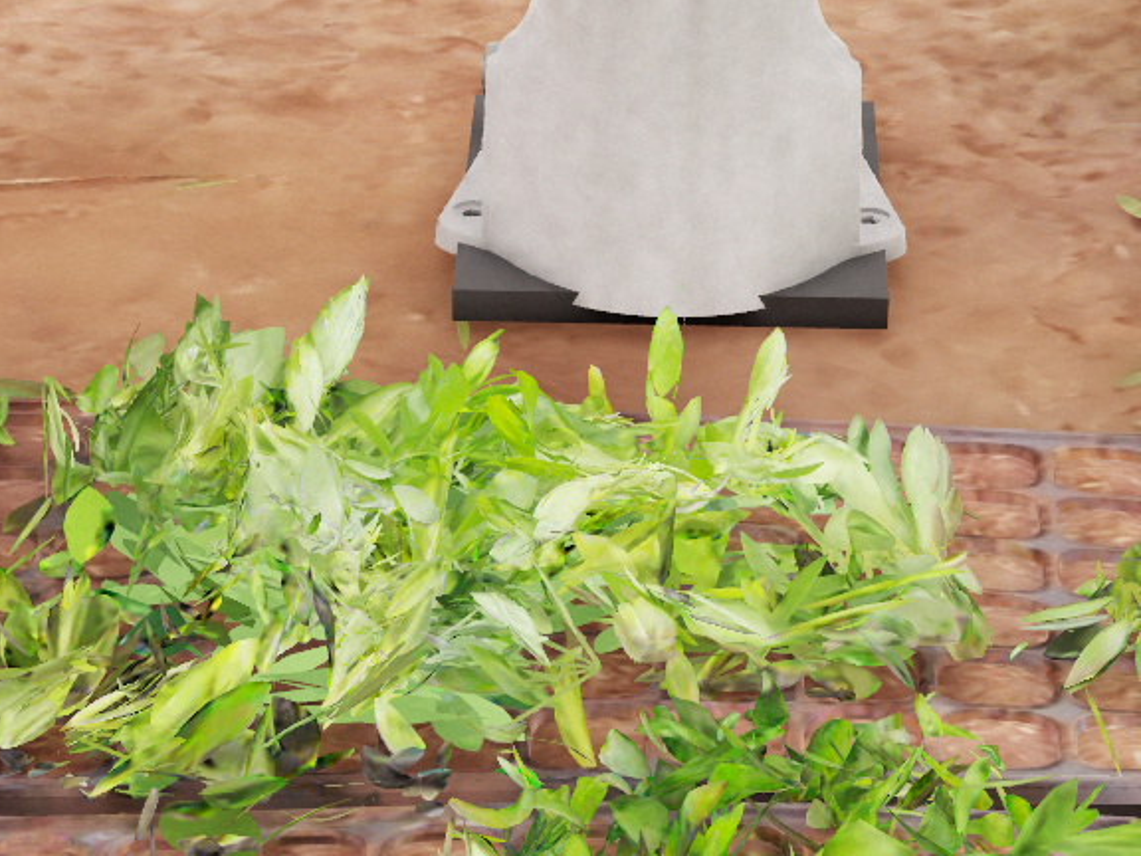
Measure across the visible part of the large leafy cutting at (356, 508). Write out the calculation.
Physical span ≈ 6.1 cm
Edge pixels: (241, 476), (427, 529)
Span in pixels = √((427 − 241)² + (529 − 476)²) = 193 px
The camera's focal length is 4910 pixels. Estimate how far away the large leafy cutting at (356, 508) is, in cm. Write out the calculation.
Depth = focal length × physical span ÷ span in pixels = 4910 × 6.1 ÷ 193 = 155.2 cm
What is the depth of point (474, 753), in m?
1.536
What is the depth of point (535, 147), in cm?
192.6
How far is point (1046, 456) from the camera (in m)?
1.727
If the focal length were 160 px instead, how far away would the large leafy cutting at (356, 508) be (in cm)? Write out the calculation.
Depth = focal length × physical span ÷ span in pixels = 160 × 6.1 ÷ 193 = 5.1 cm
